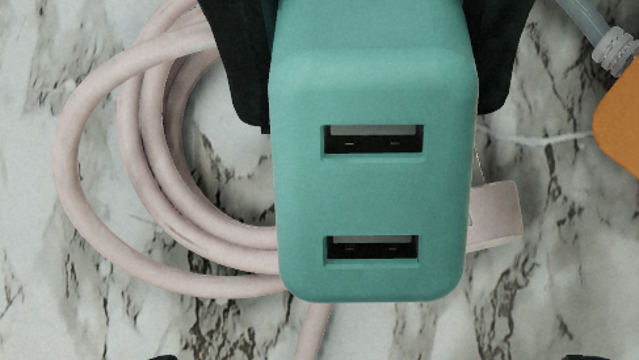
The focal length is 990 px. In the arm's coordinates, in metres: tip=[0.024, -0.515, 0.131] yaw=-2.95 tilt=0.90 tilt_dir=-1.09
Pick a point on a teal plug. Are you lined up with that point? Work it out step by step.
Teal plug: at (407, 108)
Going straight down, the gripper lands at: (576, 245)
Offset right in the picture: about 0.002 m
Offset up in the picture: about 0.029 m
Picture right, in the arm's axes = (cos(yaw), sin(yaw)) = (cos(-2.95), sin(-2.95)) = (-0.982, -0.190)
Picture up, in the arm's axes = (-sin(yaw), cos(yaw)) = (0.190, -0.982)
Move = offset right * picture right + offset up * picture up = 0.002 * (-0.982, -0.190) + 0.029 * (0.190, -0.982) = (0.004, -0.029) m
New position = tip + move = (0.024, -0.515) + (0.004, -0.029) = (0.028, -0.544) m
Distance to move = sqrt(0.004^2 + (-0.029)^2) = 0.029 m
Lined up (within 0.02 m)? 0.029 >= 0.02, so no
